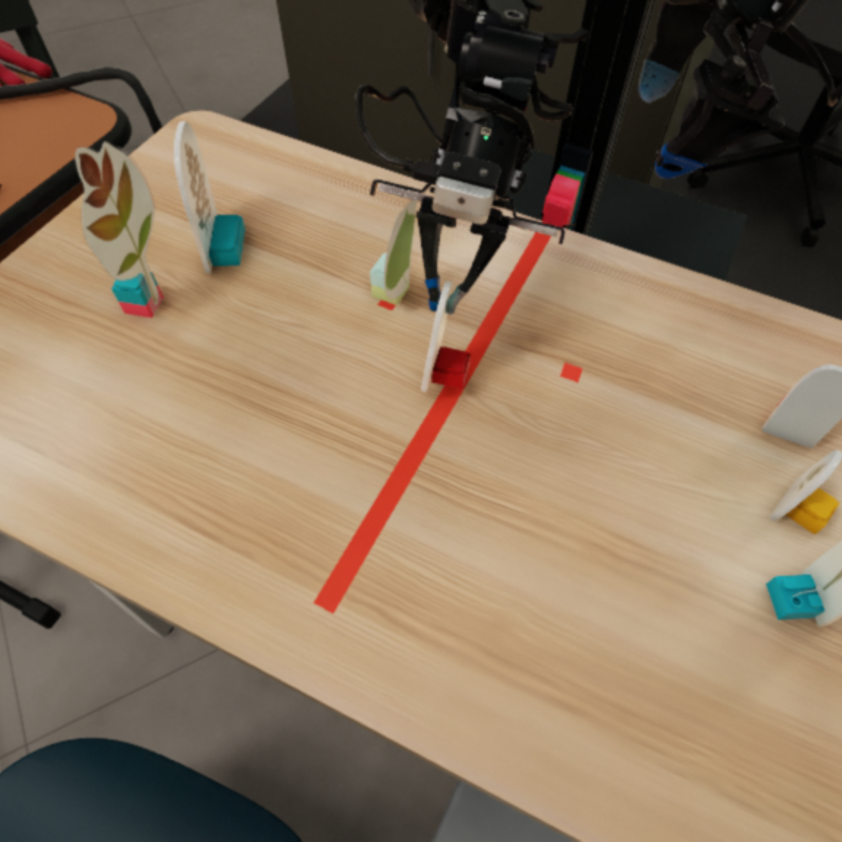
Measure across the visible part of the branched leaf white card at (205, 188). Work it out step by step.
True span ≈ 15.6 cm
Edges: (183, 121), (230, 265)
Apparent span = √((230 − 183)² + (265 − 121)²) = 151 px
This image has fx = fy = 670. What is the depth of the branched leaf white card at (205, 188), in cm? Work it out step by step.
Distance from the camera = focal length × true span / apparent span = 670 × 15.6 / 151 = 69.2 cm
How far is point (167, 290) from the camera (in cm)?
75.1
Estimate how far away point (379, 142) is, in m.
1.641
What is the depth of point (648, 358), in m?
0.715
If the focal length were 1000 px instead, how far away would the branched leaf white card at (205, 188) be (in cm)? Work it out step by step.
Distance from the camera = focal length × true span / apparent span = 1000 × 15.6 / 151 = 103.3 cm
